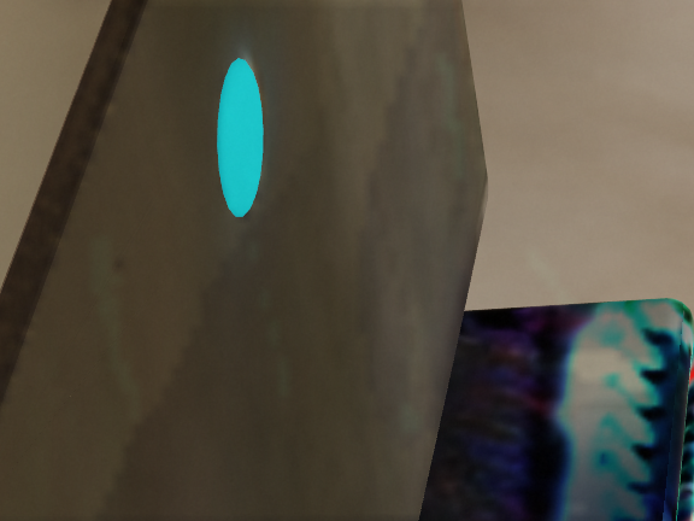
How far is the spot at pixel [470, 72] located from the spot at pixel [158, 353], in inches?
approx. 12.6 in
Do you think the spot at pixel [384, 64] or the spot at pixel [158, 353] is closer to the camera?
the spot at pixel [158, 353]
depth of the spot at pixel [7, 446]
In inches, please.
approx. 15.1 in
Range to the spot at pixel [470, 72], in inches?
approx. 29.9 in
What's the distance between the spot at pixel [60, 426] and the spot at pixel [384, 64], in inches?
approx. 10.1 in
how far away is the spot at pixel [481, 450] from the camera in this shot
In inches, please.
approx. 28.2 in
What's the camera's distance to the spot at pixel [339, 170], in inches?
approx. 23.5 in
